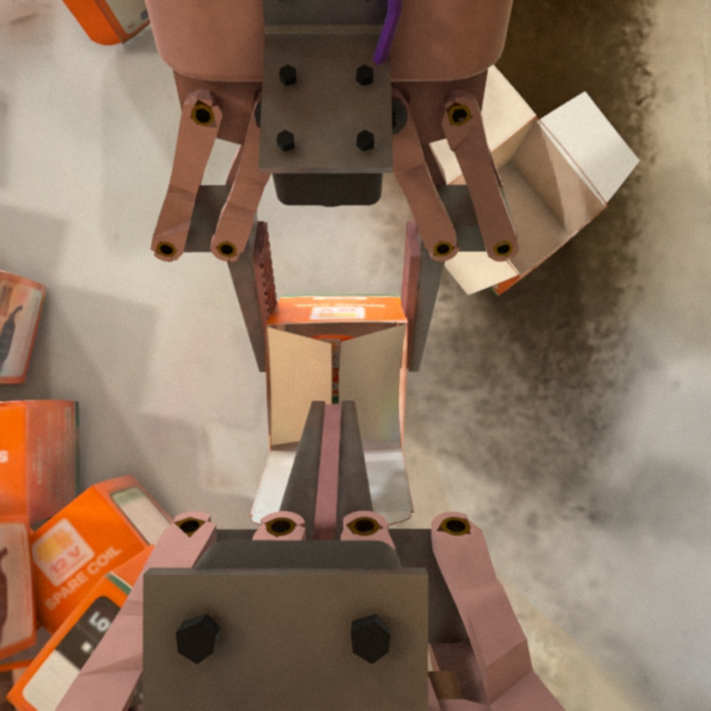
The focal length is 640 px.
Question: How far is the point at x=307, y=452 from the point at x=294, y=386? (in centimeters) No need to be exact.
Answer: Estimated: 6 cm.

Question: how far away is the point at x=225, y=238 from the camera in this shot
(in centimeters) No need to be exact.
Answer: I'd estimate 19 cm.

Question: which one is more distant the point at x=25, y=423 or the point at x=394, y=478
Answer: The point at x=25, y=423, I'd say.

